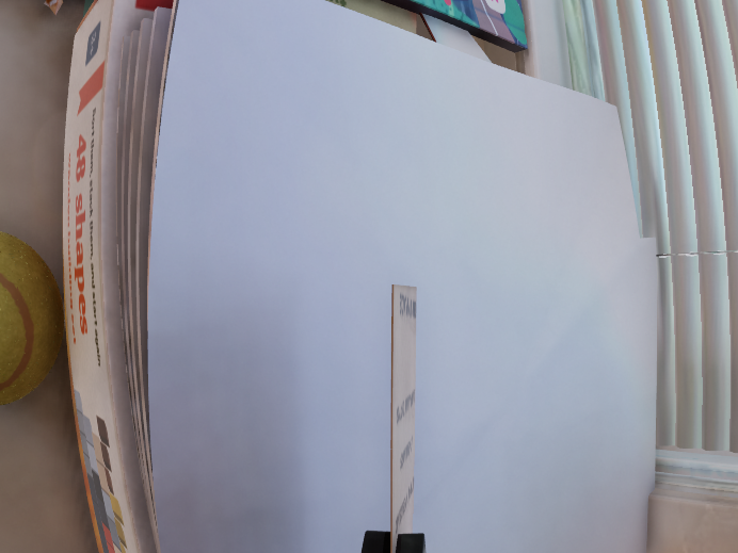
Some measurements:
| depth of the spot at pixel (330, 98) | 17.6 cm |
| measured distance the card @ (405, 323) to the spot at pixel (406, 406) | 2.0 cm |
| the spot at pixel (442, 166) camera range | 21.0 cm |
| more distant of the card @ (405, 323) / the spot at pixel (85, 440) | the spot at pixel (85, 440) |
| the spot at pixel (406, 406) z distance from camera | 13.0 cm |
